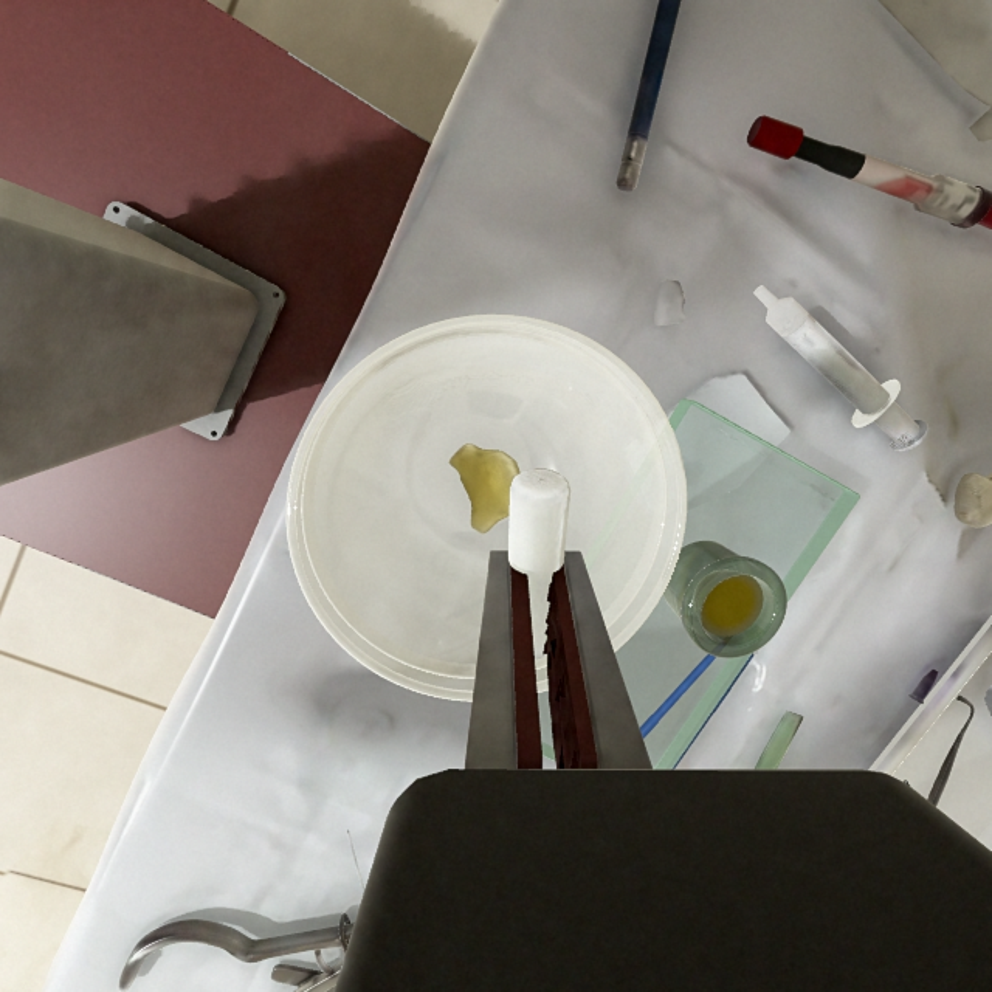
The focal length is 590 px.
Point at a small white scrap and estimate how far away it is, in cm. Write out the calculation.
Pixel: (667, 290)
Edge pixels: (669, 280), (669, 323)
Apparent span = 323 - 280 = 43 px
Actual span ≈ 1.4 cm
Distance = focal length · actual span / apparent span = 590 · 1.4 / 43 = 19.2 cm
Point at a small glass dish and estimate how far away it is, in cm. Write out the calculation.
Pixel: (715, 606)
Edge pixels: (703, 650), (744, 556)
Apparent span = √((744 - 703)² + (650 - 556)²) = 103 px
Actual span ≈ 3.5 cm
Distance = focal length · actual span / apparent span = 590 · 3.5 / 103 = 20.0 cm
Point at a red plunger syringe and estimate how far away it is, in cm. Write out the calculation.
Pixel: (932, 196)
Edge pixels: (795, 153), (987, 212)
Apparent span = √((987 - 795)² + (212 - 153)²) = 201 px
Actual span ≈ 7.1 cm
Distance = focal length · actual span / apparent span = 590 · 7.1 / 201 = 20.8 cm
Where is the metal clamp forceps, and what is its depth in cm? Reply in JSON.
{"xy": [343, 932], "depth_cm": 25.0}
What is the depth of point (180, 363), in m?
0.472
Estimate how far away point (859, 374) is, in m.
0.214
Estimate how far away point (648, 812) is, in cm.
2.3
